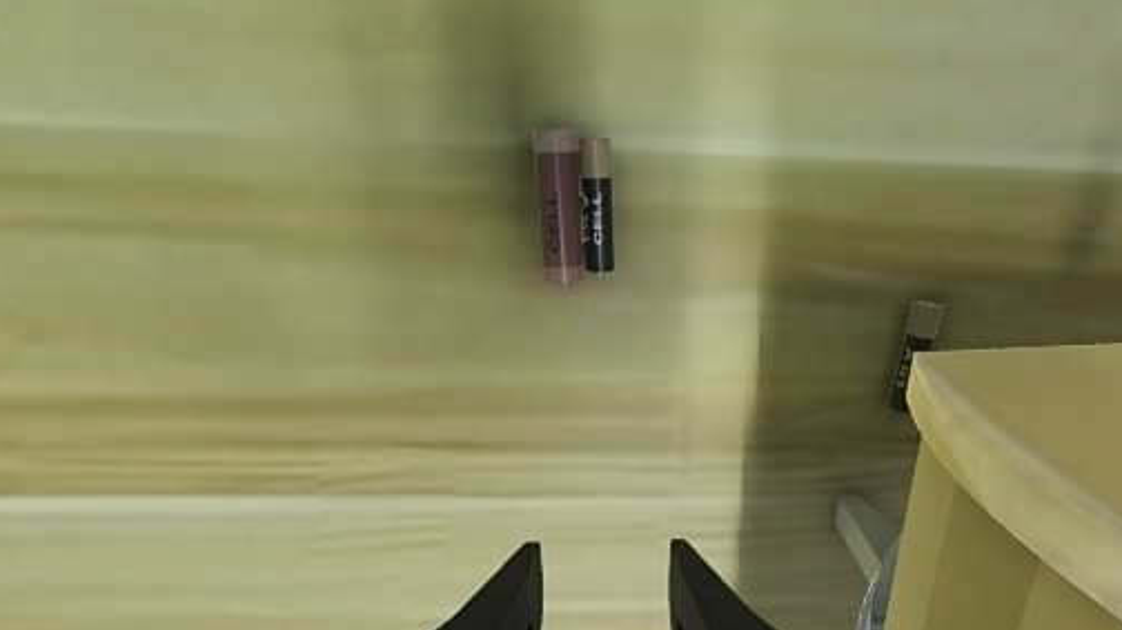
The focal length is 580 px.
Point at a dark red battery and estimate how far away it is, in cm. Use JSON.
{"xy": [562, 243], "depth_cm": 19.5}
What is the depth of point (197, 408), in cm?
22.4
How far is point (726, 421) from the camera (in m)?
0.240
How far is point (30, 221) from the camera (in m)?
0.196
